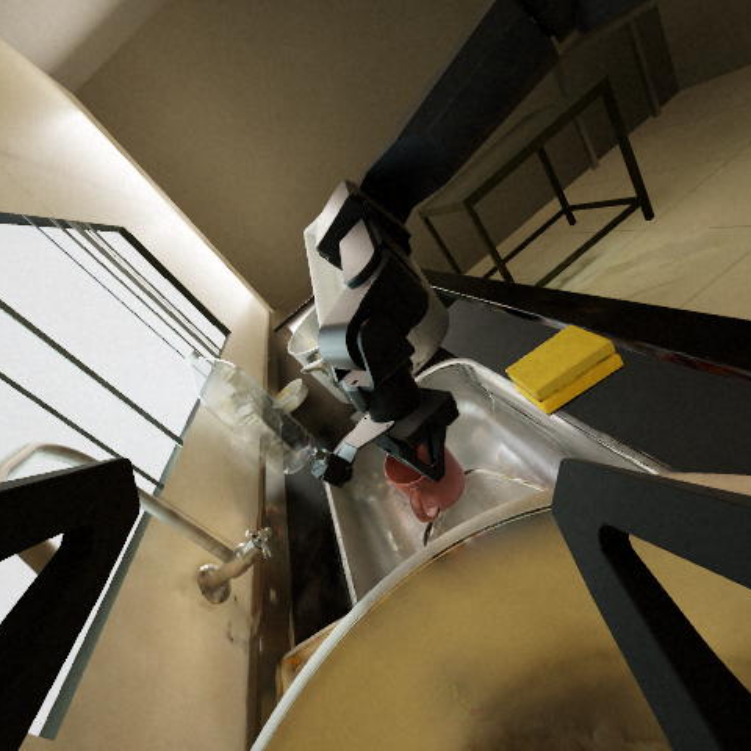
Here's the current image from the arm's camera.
Planning a pinch grasp on the clear plastic bottle located at x=280, y=449: how wide is it?

approx. 104 mm

Length of the clear plastic bottle located at x=280, y=449 (longest side)?

approx. 306 mm

How far off is the yellow sponge located at x=535, y=377 from whoever took this picture?

approx. 469 mm

